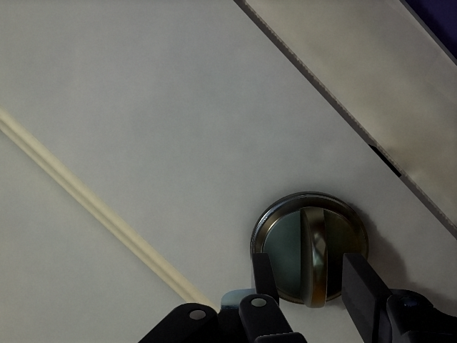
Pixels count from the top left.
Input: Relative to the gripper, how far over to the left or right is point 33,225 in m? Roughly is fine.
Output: left 0.15 meters
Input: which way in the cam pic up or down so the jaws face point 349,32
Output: up
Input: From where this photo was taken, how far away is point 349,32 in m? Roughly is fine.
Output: ~0.19 meters
